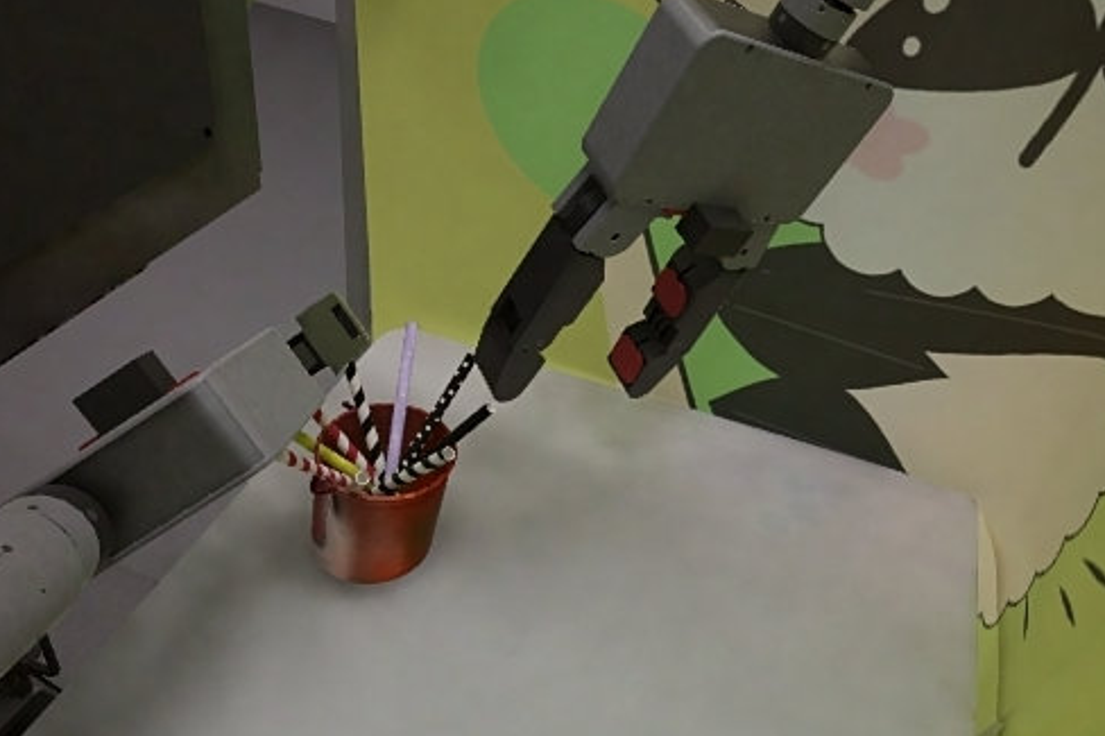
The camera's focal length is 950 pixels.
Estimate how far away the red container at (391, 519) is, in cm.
73.0
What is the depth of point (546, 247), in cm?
61.4
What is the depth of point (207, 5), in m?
0.47
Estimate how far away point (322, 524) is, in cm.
70.4
